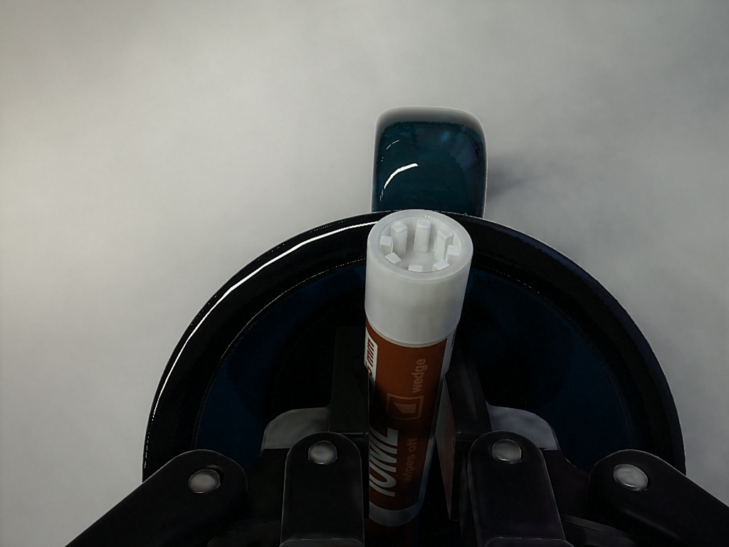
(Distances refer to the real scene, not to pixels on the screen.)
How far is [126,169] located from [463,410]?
0.499 ft

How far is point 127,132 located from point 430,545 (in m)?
0.163

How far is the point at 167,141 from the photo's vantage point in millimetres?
225

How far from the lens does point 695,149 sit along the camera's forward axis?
225 millimetres

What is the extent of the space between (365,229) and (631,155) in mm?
133

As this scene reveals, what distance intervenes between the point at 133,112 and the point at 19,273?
6.5 centimetres

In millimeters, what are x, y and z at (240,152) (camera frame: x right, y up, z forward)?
(-41, 40, 225)

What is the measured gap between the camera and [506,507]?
99mm

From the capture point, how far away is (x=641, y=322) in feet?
0.728

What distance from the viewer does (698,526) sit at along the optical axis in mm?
96

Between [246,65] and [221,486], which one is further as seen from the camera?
[246,65]

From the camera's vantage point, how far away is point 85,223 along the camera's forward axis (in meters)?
0.223

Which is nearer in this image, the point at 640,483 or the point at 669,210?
the point at 640,483

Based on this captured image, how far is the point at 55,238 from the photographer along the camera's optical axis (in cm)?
22.3

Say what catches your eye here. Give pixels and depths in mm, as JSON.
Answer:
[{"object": "marker", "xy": [429, 280], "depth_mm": 109}]

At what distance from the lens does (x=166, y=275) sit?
0.730 ft

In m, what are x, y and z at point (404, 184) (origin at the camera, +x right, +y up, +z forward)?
(0.008, 0.019, 0.142)
